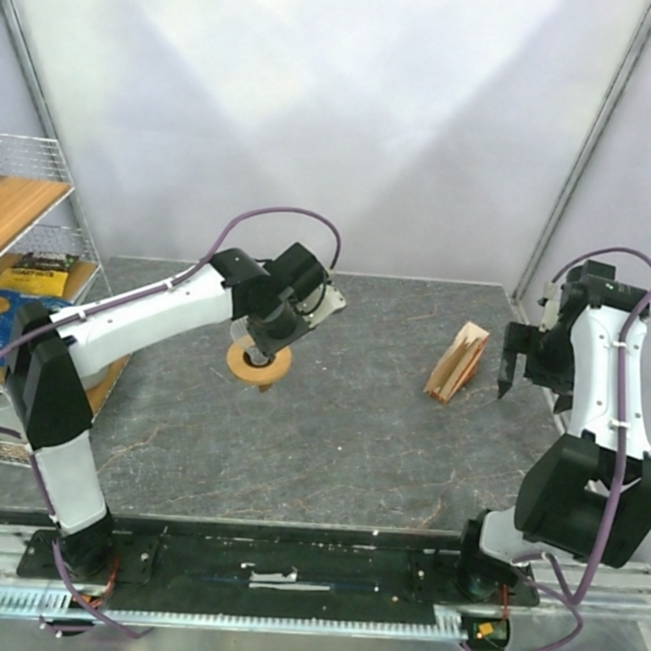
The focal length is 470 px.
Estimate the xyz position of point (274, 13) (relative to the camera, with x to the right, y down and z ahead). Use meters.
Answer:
(-0.099, -0.602, 0.900)

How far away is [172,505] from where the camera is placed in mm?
812

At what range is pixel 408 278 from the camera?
132.4 cm

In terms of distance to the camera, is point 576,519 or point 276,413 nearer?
point 576,519

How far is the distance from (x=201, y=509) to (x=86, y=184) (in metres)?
0.852

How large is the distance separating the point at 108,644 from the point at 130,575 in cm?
8.8

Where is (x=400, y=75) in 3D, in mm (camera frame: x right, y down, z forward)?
(156, -519, 969)

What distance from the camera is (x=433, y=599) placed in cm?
71.9

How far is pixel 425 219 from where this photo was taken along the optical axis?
3.946 ft

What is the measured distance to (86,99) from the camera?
3.353ft

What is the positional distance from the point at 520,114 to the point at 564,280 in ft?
1.309

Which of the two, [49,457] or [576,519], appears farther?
[49,457]

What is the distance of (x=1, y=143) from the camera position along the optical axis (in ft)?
2.978

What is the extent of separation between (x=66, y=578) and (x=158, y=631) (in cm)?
18.2

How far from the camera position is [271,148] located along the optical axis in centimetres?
108.6

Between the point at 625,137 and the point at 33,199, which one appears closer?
the point at 33,199

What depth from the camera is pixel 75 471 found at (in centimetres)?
56.2
